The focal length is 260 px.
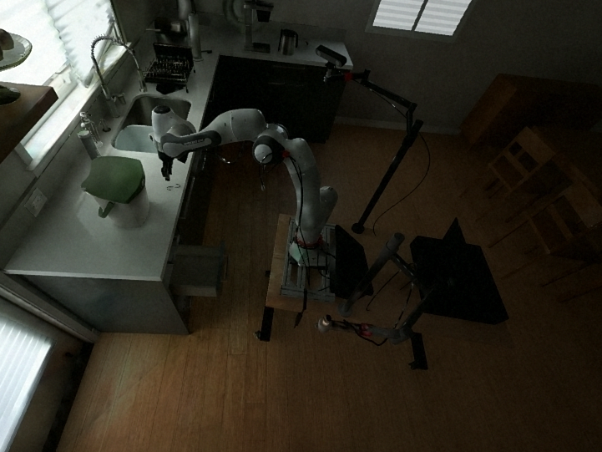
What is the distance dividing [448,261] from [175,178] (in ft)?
4.945

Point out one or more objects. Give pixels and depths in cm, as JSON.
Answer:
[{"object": "white bin", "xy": [119, 178], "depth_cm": 101.5}, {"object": "dish rack", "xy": [174, 59], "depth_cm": 211.9}, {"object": "drawer", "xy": [204, 277], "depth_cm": 137.8}]

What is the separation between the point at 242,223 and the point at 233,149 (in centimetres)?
115.1

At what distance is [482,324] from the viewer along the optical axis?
54.76 inches

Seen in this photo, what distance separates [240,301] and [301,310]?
880 mm

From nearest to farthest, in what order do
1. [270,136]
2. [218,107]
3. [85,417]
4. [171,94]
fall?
[270,136] → [85,417] → [171,94] → [218,107]

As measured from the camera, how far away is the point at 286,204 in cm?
273.3

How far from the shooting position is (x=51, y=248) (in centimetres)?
97.4

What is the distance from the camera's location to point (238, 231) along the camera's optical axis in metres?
2.379

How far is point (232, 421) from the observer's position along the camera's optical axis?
1.427 meters

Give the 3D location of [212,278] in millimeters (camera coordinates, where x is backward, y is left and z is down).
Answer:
(-1387, 517, 298)

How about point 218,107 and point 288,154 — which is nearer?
point 288,154

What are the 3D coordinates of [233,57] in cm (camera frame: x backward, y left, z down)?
(-264.0, 69.8, -162.2)

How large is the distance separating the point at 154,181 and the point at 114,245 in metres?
0.438

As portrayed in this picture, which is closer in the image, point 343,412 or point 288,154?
point 288,154

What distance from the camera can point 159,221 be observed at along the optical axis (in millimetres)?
1185

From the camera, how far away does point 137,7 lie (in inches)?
84.88

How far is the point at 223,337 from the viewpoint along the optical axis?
5.680 ft
